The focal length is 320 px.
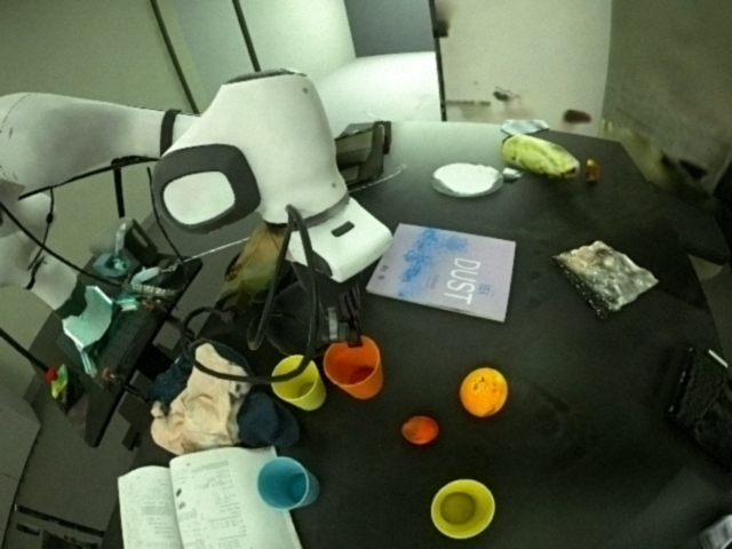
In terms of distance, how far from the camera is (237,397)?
17.99 inches

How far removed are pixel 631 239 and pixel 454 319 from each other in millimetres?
542

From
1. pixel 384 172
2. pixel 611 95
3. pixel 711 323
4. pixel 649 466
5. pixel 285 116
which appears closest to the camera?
pixel 285 116

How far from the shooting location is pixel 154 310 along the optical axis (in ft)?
2.280

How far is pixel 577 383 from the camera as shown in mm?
432

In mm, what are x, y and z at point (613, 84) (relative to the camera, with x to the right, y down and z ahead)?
(1388, -1068, 1155)

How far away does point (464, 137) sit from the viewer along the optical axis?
41.52 inches

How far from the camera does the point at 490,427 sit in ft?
1.398

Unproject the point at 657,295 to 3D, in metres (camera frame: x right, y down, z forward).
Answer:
(0.644, 0.047, 0.489)

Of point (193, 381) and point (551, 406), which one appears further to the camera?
point (193, 381)

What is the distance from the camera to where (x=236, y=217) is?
25.3 cm

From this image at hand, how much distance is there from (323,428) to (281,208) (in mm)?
377

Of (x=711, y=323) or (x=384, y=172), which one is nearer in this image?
(x=711, y=323)

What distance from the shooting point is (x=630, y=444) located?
333mm

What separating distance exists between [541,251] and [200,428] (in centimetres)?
76.4

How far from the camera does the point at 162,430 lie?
44.8 cm

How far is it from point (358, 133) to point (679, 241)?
942 millimetres

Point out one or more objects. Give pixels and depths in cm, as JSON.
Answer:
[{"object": "crinkled bag", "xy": [617, 280], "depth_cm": 52.9}, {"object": "orange cup", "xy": [339, 361], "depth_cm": 44.8}, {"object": "blue cup", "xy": [281, 478], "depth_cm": 40.1}, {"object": "yellow cup", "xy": [476, 503], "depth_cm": 34.4}]
